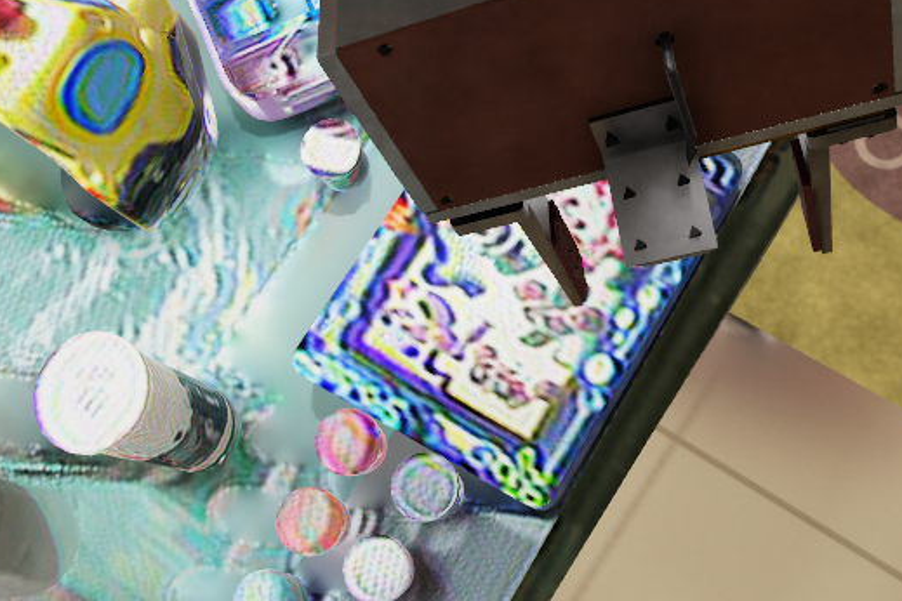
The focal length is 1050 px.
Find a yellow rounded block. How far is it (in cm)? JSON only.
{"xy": [112, 127], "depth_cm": 55.8}
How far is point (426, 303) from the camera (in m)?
0.52
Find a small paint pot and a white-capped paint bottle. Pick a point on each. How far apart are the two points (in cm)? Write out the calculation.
Small paint pot: at (334, 150), depth ≈ 55.9 cm
White-capped paint bottle: at (205, 447), depth ≈ 52.5 cm
Offset in the image plane ≈ 16.5 cm
Depth offset = 55.9 - 52.5 = 3.4 cm
Distance = √(offset in the image plane² + depth offset²) = √(16.5² + 3.4²) = 16.8 cm
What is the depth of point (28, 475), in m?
0.58
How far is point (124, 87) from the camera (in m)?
0.56
